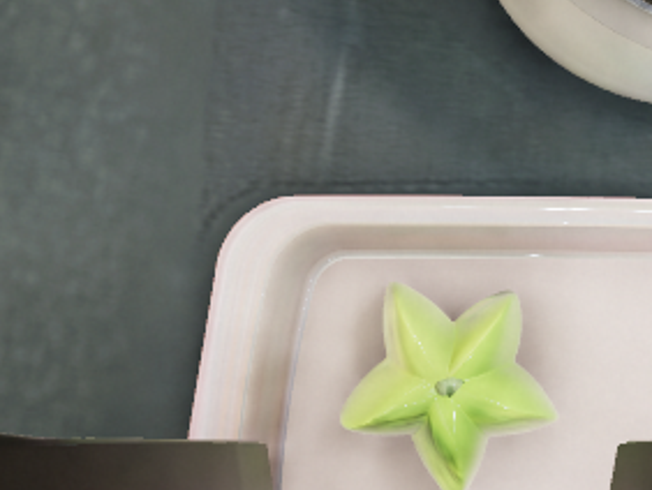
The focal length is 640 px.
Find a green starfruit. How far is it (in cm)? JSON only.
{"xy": [468, 394], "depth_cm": 12.4}
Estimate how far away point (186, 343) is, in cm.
15.6
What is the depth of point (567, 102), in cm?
16.1
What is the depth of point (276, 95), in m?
0.161
